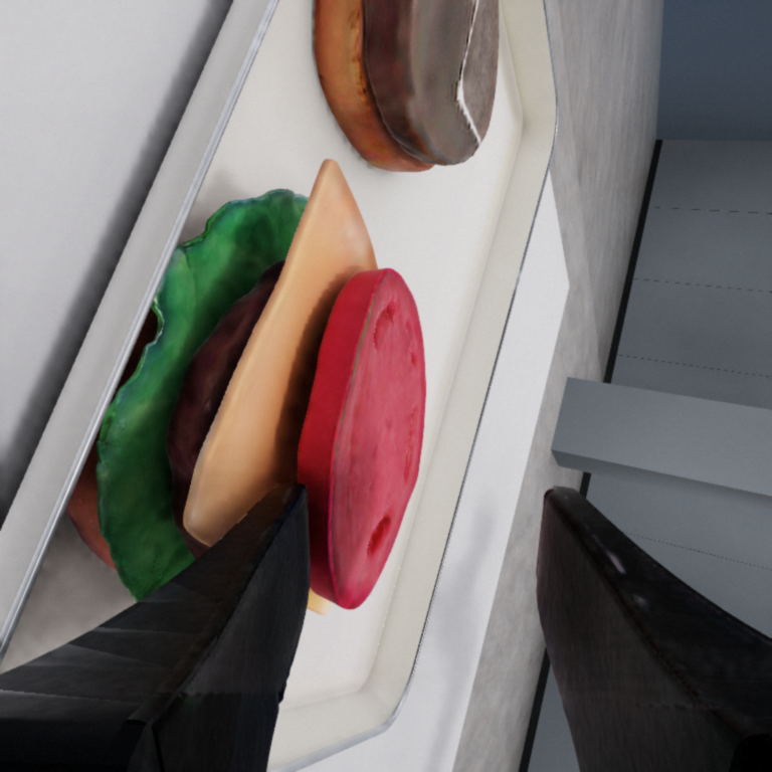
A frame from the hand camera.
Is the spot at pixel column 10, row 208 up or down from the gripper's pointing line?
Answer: In the gripper's frame, the vertical direction toward the spot at pixel column 10, row 208 is up.
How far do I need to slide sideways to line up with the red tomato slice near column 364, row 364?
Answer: The horizontal offset in the image from the tool tip to the red tomato slice near column 364, row 364 is 1.2 cm to the left.
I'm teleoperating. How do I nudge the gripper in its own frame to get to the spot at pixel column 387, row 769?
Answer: The hand-frame displacement from the fingertips to the spot at pixel column 387, row 769 is 1.1 cm to the left, 30.1 cm down and 17.1 cm forward.
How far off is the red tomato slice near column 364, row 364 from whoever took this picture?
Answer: The camera sees the red tomato slice near column 364, row 364 at a depth of 13.2 cm.
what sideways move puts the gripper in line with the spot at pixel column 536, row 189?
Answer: The arm's lateral step to align the jaws with the spot at pixel column 536, row 189 is 7.6 cm to the right.
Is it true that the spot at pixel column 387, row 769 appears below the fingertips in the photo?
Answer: Yep.
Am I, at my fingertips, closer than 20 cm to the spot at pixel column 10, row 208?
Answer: Yep.
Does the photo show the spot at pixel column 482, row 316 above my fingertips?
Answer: Yep.
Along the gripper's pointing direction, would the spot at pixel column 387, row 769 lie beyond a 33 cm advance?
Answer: Nope.
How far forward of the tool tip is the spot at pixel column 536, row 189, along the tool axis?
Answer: Along the gripper's pointing direction, the spot at pixel column 536, row 189 lies ahead of the fingertips by 30.5 cm.
